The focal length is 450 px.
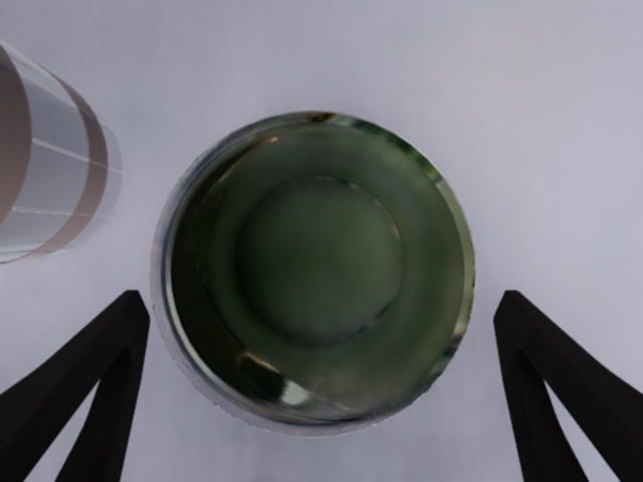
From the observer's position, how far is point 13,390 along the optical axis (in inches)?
3.39

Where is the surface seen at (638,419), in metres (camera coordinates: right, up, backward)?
(0.055, -0.031, -0.079)

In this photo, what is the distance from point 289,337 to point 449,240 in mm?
88

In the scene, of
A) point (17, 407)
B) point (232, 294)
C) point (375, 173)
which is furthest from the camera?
point (232, 294)

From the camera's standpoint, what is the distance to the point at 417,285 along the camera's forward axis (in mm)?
149

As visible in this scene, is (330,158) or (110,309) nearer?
(110,309)

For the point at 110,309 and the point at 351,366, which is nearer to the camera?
the point at 110,309

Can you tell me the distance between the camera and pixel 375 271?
179 millimetres

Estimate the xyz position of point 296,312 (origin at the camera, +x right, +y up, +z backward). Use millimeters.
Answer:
(-10, -28, -179)

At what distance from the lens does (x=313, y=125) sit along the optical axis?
10.7 centimetres

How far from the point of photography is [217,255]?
0.153m

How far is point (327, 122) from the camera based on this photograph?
0.342 ft

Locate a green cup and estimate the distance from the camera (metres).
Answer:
(294, 267), 0.180 metres

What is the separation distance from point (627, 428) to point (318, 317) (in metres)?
0.114

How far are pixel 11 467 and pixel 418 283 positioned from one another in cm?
11.3

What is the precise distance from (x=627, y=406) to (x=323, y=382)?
0.076 meters

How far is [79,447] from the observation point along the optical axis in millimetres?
109

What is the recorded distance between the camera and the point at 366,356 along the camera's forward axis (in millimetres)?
146
